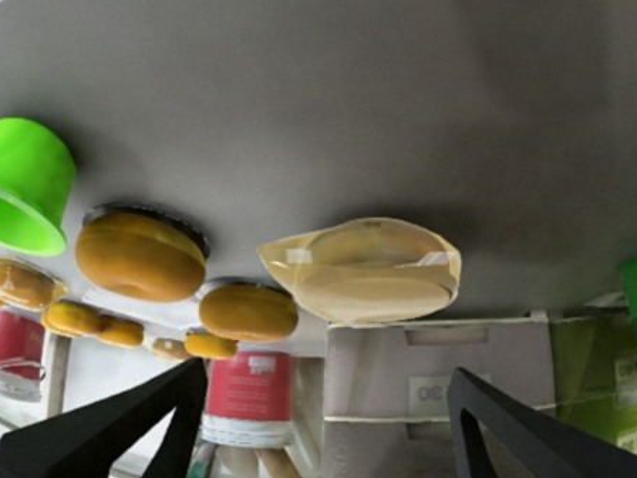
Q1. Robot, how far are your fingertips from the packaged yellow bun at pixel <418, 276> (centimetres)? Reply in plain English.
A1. 6 cm in a straight line.

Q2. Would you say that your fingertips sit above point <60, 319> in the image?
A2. No.

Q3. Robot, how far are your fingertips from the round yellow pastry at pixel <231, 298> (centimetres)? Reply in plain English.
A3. 15 cm in a straight line.

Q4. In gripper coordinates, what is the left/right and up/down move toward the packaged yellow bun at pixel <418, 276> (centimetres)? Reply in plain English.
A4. Shift 4 cm right and 2 cm up.

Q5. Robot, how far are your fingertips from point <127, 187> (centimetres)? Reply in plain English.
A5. 13 cm in a straight line.

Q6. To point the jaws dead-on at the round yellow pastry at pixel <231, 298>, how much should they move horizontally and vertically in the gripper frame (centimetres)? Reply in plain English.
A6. It's 8 cm left and 4 cm down in the gripper's frame.

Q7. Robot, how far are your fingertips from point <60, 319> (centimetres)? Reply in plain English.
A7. 42 cm in a straight line.

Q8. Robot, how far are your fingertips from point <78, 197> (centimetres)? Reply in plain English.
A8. 16 cm in a straight line.

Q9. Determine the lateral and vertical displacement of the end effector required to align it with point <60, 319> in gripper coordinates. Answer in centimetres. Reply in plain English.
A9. In the gripper's own frame, pointing the fingers straight at point <60, 319> calls for a shift of 36 cm left and 12 cm down.

